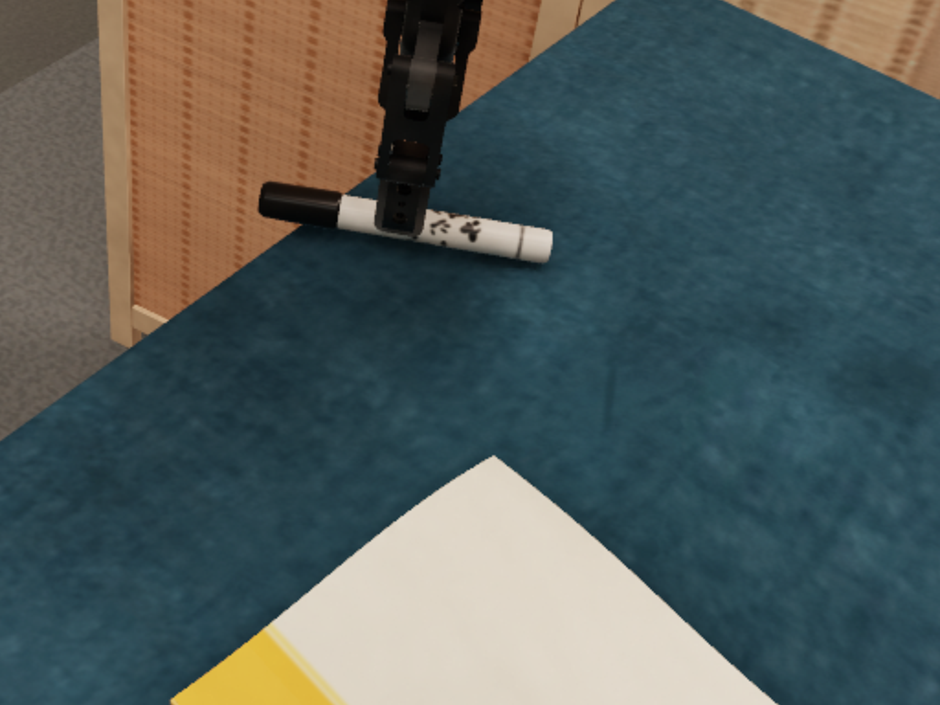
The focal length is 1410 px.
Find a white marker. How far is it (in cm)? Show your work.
Position in the image: (489, 239)
Opposite edges: (259, 196), (550, 250)
Size in pixels = √((550 - 259)² + (250 - 196)²) = 296 px
Actual size ≈ 14.1 cm
Distance from the camera = focal length × actual size / size in pixels = 1410 × 14.1 / 296 = 67.2 cm
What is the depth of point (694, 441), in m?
0.603
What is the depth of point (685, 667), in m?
0.497
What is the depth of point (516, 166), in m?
0.732
